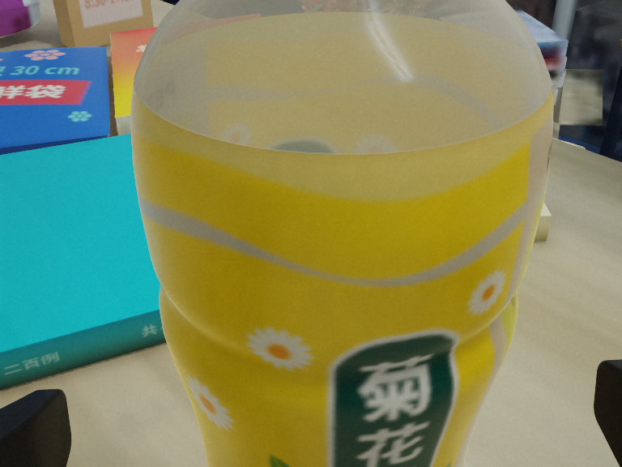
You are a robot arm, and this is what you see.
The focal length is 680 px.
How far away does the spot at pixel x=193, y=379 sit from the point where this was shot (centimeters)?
Approximately 11 cm

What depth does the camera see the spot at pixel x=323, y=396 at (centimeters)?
Approximately 10 cm

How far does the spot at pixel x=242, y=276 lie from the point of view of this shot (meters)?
Approximately 0.09 m

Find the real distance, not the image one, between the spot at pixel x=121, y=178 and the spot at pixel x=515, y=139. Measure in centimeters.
Approximately 35 cm

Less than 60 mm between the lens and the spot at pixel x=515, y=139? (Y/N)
N

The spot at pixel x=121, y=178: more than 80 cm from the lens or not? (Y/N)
N

